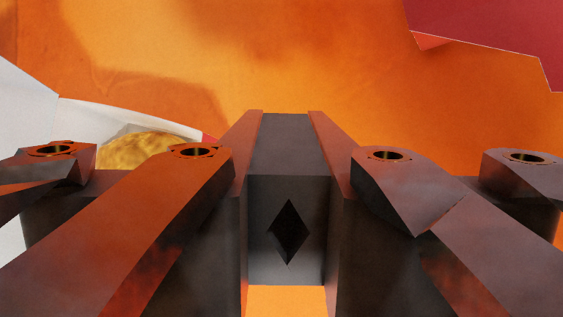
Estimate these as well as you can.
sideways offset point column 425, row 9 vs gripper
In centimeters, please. Around 6.0 centimeters right.
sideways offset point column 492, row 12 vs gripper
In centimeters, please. Around 8.3 centimeters right.
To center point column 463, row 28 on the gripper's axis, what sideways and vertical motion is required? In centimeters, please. Move the gripper 7.3 centimeters right and 3.6 centimeters up.
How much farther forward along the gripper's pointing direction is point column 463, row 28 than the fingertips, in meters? Looks like 0.049 meters.
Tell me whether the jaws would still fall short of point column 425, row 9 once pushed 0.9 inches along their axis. yes
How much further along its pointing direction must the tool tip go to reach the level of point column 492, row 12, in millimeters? I'd say 47 millimeters.
